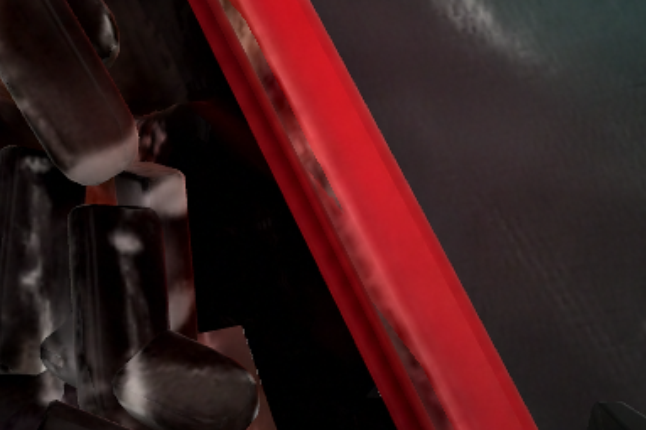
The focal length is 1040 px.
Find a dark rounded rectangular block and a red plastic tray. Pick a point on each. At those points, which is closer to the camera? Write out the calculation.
Dark rounded rectangular block: pixel (54, 75), depth ≈ 19.3 cm
Red plastic tray: pixel (353, 215), depth ≈ 17.0 cm
Comparison: 17.0 < 19.3
Closer: red plastic tray
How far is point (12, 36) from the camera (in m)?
0.192
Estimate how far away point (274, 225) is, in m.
0.227
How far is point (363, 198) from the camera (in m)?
0.170
